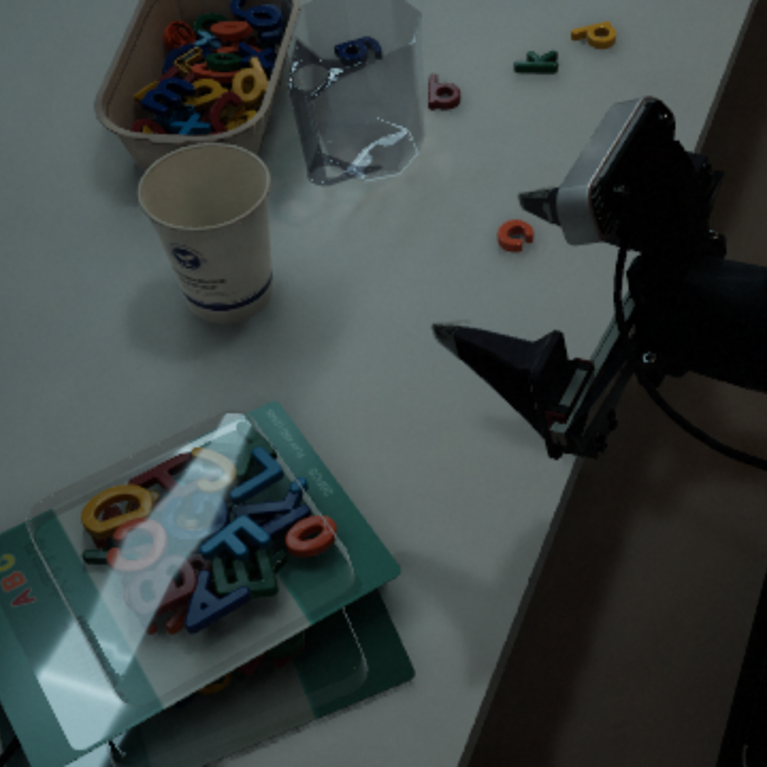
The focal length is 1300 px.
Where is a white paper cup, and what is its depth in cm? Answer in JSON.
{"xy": [192, 216], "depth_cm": 78.2}
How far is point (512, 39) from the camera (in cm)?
97.3
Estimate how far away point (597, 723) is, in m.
1.421
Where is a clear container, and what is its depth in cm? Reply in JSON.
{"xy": [350, 88], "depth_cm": 80.1}
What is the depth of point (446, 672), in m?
0.638
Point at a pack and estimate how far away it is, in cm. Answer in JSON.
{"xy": [254, 550], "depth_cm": 62.9}
